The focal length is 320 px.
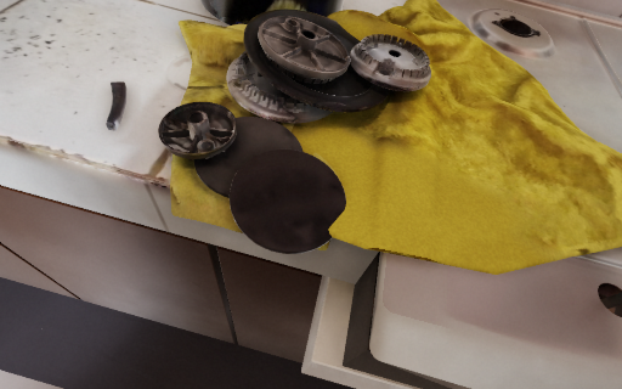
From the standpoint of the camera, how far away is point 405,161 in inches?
9.16

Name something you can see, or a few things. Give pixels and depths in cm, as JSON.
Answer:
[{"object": "black burner cap", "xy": [298, 218], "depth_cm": 19.6}]

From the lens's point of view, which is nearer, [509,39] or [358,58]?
[358,58]

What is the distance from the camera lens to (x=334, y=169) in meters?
0.227

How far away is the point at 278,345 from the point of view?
0.747 metres

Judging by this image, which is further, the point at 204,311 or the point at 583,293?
the point at 204,311

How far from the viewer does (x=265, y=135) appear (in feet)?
0.770

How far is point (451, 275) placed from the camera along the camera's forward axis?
0.621 feet

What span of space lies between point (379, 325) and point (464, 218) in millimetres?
95

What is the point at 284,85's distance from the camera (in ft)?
0.760

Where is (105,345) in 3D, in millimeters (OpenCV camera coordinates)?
(-564, 414, 877)

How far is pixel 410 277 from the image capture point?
185 millimetres

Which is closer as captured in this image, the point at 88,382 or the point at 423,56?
the point at 423,56

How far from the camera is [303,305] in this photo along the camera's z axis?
47.5 centimetres

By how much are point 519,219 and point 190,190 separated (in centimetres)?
22.1

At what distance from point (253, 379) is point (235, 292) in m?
0.524

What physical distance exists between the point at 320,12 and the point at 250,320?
532 millimetres

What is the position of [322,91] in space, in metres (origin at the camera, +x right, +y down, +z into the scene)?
(0.009, -0.079, 0.247)
